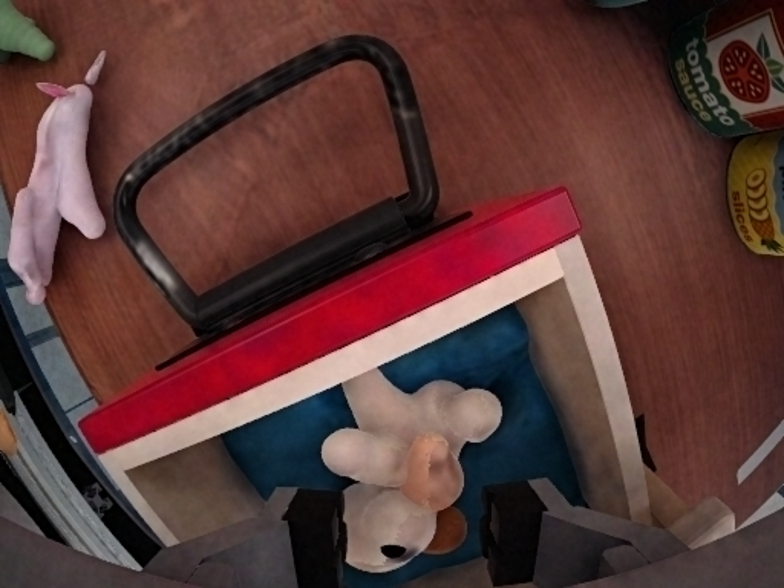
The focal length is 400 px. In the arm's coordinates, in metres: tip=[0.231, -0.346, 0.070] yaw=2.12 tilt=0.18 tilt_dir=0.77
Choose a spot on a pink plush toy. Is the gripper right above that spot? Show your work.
Pink plush toy: pixel (35, 230)
Spot straight below the gripper: (409, 485)
Error right in the image: about -0.149 m
Error up in the image: about 0.074 m
Image right, in the arm's axes = (cos(yaw), sin(yaw)) = (cos(2.12), sin(2.12)) = (-0.522, 0.853)
Image up, in the arm's axes = (-sin(yaw), cos(yaw)) = (-0.853, -0.522)
Move = error right * image right + error up * image up = -0.149 * (-0.522, 0.853) + 0.074 * (-0.853, -0.522) = (0.015, -0.166) m
Goal = tip + move = (0.231, -0.346) + (0.015, -0.166) = (0.246, -0.512) m
Length of the move = sqrt(0.015^2 + (-0.166)^2) = 0.167 m
Lined up (within 0.02 m)? 0.167 >= 0.02, so no
